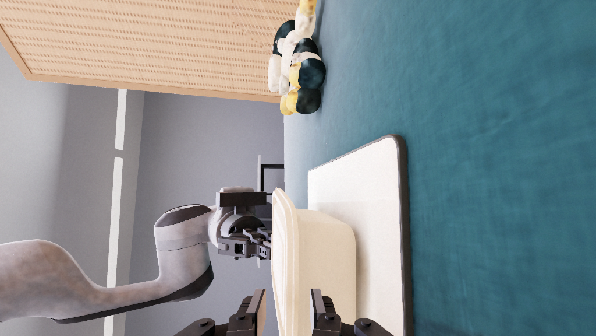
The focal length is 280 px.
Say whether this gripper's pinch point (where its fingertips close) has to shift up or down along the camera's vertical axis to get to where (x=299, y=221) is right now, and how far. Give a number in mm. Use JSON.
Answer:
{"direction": "up", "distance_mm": 47}

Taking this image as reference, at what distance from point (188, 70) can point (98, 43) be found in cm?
31.2

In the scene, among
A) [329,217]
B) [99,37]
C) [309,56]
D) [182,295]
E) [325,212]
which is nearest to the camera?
[329,217]

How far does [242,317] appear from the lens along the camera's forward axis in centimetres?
14.9

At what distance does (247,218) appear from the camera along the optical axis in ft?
1.629

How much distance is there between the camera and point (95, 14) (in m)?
0.959

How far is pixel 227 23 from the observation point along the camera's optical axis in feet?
3.343

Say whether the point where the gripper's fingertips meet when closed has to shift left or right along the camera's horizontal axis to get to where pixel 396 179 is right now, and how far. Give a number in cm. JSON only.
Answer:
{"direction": "right", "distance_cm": 7.1}

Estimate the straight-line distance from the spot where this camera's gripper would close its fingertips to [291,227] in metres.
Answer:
0.053

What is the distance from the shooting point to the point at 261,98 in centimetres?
126.5

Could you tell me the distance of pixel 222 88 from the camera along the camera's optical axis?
1215 mm

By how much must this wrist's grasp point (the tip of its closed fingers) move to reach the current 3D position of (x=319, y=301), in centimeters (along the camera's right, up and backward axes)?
(2.0, 1.1, 1.6)

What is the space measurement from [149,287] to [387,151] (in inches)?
20.42

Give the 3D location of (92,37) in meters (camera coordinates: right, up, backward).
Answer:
(-0.739, 0.469, -1.015)

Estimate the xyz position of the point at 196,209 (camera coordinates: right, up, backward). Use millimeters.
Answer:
(-204, -83, -567)

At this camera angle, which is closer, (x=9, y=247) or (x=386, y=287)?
(x=386, y=287)

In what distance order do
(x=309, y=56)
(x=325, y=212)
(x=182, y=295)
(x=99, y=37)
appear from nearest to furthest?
1. (x=325, y=212)
2. (x=309, y=56)
3. (x=182, y=295)
4. (x=99, y=37)

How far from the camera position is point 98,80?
3.734ft

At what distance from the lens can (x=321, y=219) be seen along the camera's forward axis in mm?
281

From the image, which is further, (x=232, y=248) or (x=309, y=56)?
(x=232, y=248)

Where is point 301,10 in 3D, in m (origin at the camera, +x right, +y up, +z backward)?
(0.005, 0.223, -0.399)

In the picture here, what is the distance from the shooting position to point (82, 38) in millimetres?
1015

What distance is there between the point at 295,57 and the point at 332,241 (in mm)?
268

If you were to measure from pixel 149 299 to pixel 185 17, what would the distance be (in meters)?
0.915

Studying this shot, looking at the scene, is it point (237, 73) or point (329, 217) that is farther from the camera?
point (237, 73)

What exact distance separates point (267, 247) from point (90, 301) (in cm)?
31.0

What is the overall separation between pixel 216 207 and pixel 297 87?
13.49 inches
